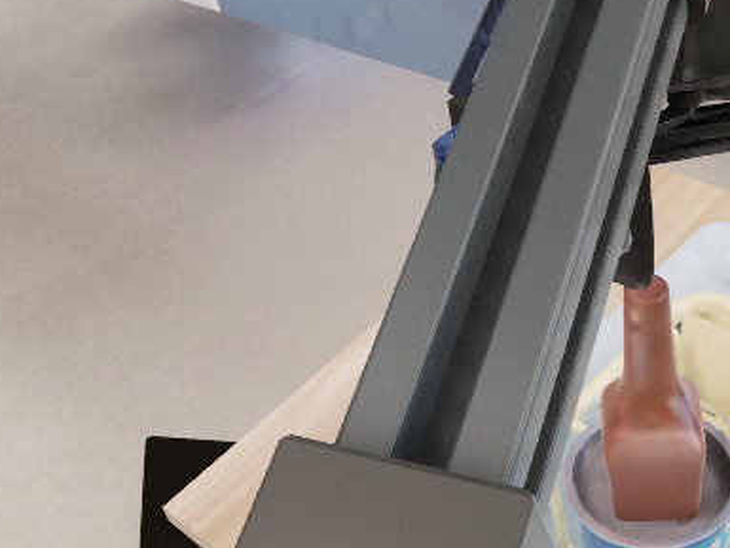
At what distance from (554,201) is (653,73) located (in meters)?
0.035

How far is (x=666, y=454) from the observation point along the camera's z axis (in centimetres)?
37.4

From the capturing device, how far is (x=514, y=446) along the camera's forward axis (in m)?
0.112

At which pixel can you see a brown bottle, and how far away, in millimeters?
(639, 412), 371 millimeters

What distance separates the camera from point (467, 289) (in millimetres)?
130

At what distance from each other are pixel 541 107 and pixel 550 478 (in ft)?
0.159

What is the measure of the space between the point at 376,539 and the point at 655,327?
0.847ft

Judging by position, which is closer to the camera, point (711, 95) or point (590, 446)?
point (711, 95)

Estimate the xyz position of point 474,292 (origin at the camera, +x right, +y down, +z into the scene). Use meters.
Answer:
(0.013, 0.002, 0.131)

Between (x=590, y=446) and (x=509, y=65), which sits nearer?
(x=509, y=65)

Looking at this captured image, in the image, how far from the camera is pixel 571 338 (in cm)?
13.2

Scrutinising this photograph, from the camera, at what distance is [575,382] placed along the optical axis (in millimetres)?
130

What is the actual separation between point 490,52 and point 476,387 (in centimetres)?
4.8

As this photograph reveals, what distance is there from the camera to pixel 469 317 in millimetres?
129

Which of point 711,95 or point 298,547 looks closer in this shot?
point 298,547

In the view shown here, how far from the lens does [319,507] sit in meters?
0.110

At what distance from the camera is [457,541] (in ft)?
0.341

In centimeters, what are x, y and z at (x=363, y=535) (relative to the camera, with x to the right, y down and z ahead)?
(0.0, 2.5, 10.7)
